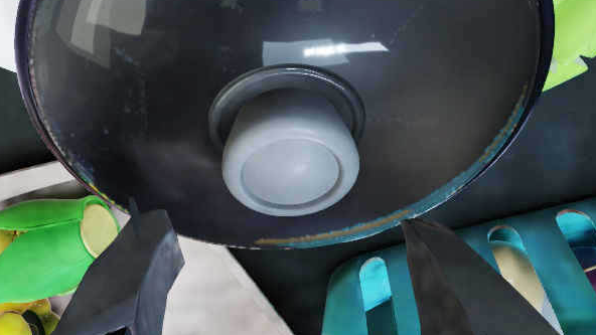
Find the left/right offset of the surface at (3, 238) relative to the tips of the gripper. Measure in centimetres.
Left: 12.0 centimeters
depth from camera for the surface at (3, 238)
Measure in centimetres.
About 29.3 centimeters
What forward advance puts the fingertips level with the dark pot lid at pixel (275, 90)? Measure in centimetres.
About 1.9 centimeters
